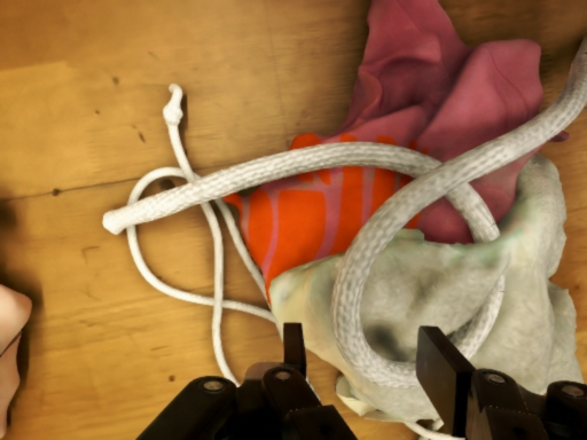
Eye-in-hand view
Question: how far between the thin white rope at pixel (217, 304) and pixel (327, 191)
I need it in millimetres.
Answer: My estimate is 102 mm.

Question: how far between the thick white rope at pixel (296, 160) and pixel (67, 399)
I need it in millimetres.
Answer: My estimate is 235 mm.

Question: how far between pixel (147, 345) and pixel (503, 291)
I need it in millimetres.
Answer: My estimate is 227 mm.

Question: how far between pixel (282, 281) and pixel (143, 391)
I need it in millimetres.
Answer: My estimate is 137 mm.

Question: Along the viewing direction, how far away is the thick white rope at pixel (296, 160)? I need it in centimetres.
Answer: Approximately 22.0 cm.

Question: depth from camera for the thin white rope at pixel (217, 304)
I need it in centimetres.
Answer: About 27.2 cm from the camera.

